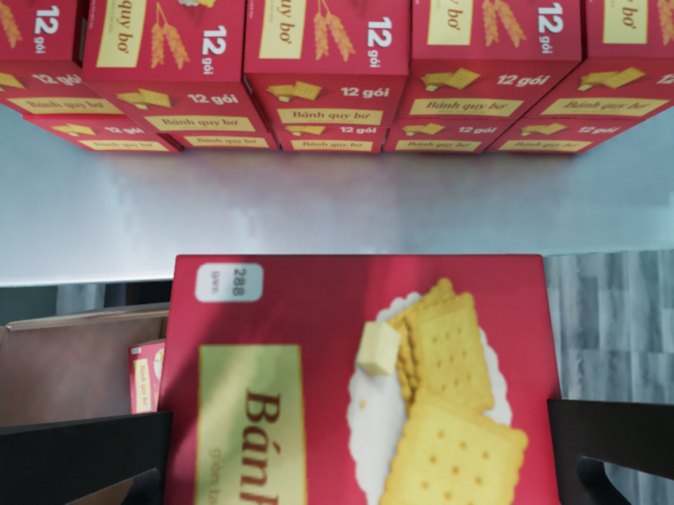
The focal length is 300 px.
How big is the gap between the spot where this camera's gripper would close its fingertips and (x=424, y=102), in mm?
200

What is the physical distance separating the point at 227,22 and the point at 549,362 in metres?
0.216

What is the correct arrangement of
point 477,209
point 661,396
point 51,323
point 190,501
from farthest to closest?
point 661,396, point 51,323, point 477,209, point 190,501

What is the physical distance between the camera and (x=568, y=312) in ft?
3.498

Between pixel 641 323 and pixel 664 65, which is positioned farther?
pixel 641 323

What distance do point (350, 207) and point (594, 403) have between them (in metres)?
0.237

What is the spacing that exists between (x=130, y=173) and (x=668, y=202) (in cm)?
49.9

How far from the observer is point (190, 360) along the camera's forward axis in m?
0.069

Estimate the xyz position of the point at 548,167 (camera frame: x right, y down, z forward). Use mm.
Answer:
(196, -79, 279)

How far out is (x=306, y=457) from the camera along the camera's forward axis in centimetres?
6.5

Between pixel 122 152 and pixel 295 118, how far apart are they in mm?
190

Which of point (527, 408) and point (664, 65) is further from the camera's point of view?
point (664, 65)

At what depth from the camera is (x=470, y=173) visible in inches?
11.04

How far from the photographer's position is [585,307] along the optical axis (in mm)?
1066

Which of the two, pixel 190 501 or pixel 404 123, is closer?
pixel 190 501

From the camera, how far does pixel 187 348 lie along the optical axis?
6.9 centimetres

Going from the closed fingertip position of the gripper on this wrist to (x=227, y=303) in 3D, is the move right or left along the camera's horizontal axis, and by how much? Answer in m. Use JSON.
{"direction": "left", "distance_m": 0.032}

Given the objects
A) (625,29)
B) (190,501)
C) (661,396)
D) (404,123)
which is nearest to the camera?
(190,501)

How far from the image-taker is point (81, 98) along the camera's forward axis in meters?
0.207

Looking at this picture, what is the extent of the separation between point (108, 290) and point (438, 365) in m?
0.744

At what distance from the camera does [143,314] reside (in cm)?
32.3

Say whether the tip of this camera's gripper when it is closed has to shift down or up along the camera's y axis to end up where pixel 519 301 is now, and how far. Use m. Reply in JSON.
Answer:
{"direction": "up", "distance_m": 0.033}

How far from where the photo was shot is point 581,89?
0.188 meters

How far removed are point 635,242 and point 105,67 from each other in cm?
42.3

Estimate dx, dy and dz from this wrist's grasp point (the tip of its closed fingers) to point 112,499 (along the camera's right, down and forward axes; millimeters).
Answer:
(-337, 320, 371)

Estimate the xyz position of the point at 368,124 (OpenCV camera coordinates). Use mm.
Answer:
(23, -94, 222)

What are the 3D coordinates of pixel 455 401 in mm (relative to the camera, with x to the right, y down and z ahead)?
(27, 33, 68)
